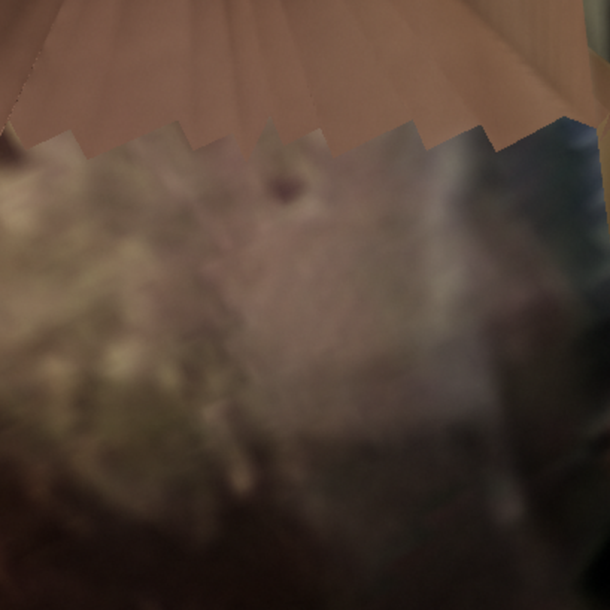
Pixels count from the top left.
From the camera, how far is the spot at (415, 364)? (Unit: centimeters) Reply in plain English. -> Measured from the camera, the spot at (415, 364) is 10.6 centimeters away.
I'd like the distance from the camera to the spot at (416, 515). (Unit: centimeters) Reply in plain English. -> The distance from the camera to the spot at (416, 515) is 11.1 centimeters.
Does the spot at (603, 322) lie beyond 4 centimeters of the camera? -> yes
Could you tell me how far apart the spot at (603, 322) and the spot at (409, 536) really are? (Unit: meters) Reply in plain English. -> The 3D distance between the spot at (603, 322) and the spot at (409, 536) comes to 0.032 meters.
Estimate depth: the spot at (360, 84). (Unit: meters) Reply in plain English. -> Looking through the camera, the spot at (360, 84) is about 0.098 meters away.
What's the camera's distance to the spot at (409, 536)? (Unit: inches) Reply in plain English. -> From where the picture was taken, the spot at (409, 536) is about 4.4 inches away.
